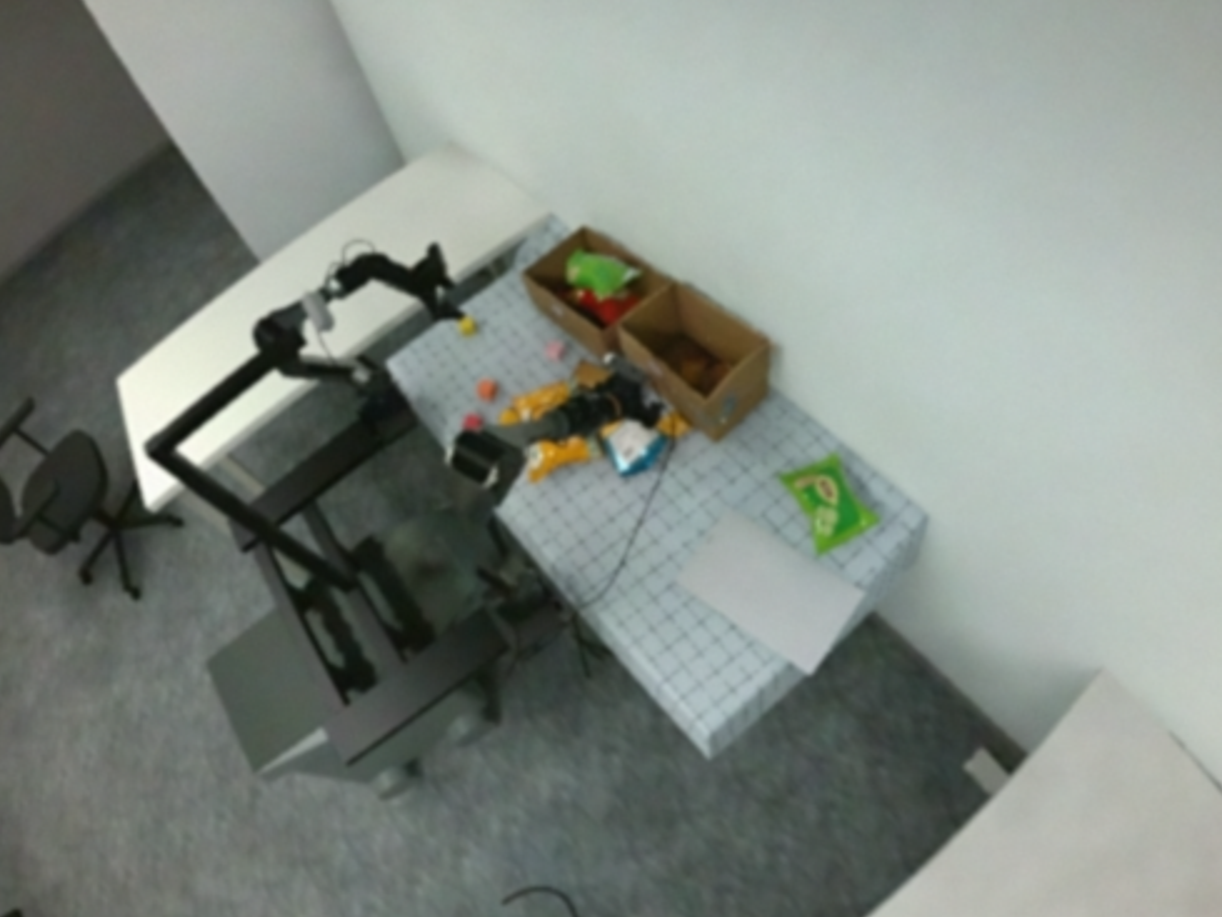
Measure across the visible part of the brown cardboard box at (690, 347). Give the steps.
Real size ~ 33.5 cm
Edges: (640, 305), (757, 404)
Size in the image = sqrt((757 - 640)**2 + (404 - 305)**2) = 153 px
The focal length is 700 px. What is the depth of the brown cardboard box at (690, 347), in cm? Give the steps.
Distance from the camera = focal length * real size / size in the image = 700 * 33.5 / 153 = 153.3 cm
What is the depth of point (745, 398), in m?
1.473
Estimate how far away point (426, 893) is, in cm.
171.3
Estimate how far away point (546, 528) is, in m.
1.474
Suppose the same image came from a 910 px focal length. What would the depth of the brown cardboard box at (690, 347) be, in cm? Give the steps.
Distance from the camera = focal length * real size / size in the image = 910 * 33.5 / 153 = 199.2 cm
